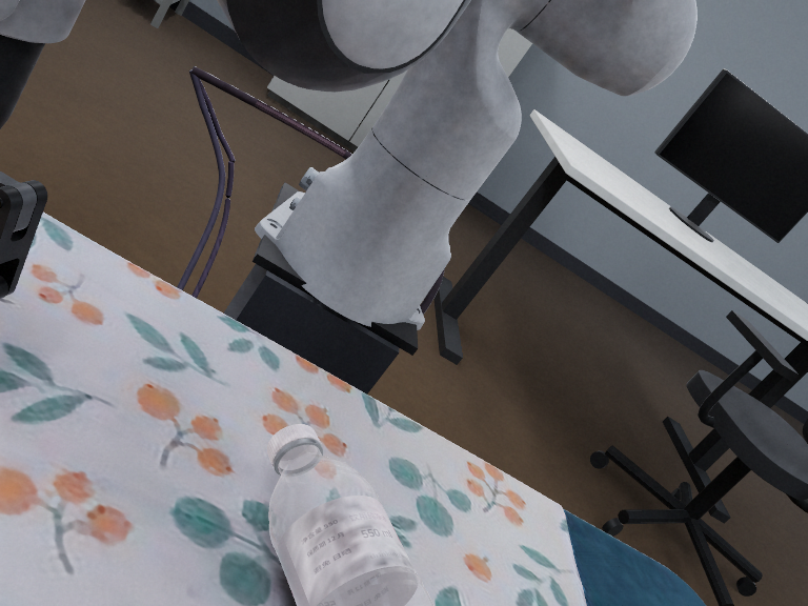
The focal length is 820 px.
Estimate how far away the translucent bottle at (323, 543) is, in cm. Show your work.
Physical size ≈ 5.8 cm
Opposite edges: (282, 565), (384, 512)
Size in pixels = sqrt((384 - 282)^2 + (565 - 512)^2) = 115 px
Depth = focal length * physical size / size in pixels = 820 * 5.8 / 115 = 41.4 cm
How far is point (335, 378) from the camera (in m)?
0.64
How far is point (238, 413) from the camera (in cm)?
53.1
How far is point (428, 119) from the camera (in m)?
0.68
